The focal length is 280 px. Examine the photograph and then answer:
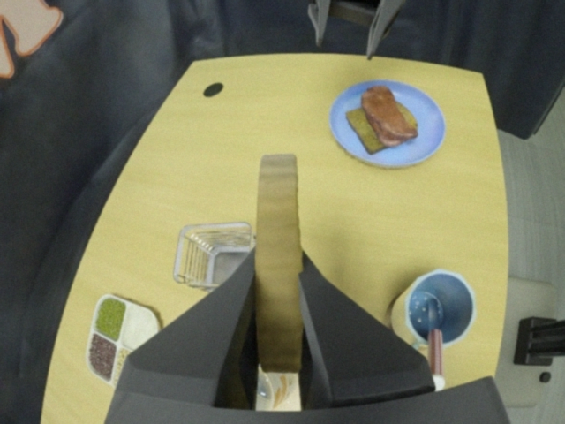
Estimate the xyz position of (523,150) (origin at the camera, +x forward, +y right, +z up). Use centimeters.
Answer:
(111.2, 130.9, 33.4)

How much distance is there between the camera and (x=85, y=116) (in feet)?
1.954

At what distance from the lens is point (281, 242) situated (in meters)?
0.086

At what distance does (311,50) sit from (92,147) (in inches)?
38.64

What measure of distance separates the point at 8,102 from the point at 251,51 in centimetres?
101.4

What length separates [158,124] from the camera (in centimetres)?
64.1

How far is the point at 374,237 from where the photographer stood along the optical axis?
40.0 centimetres

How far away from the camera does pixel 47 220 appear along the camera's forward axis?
1.844 ft

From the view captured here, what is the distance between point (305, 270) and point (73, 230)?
86.3 cm

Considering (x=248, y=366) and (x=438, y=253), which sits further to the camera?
(x=438, y=253)

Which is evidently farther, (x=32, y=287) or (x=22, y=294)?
(x=32, y=287)

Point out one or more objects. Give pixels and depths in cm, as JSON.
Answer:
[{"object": "brown toast slice", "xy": [279, 286], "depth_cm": 8.2}, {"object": "brown meat slice", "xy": [388, 140], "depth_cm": 42.7}, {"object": "wire container", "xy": [216, 276], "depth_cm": 42.6}, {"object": "steak", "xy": [373, 98], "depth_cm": 45.2}]

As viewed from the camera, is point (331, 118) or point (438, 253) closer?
point (438, 253)

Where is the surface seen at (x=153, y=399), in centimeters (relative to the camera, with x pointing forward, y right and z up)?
(3.4, -2.1, -3.0)

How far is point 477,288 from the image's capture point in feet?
1.075

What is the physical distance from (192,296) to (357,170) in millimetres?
341

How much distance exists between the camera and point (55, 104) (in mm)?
491

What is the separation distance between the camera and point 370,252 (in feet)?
1.286
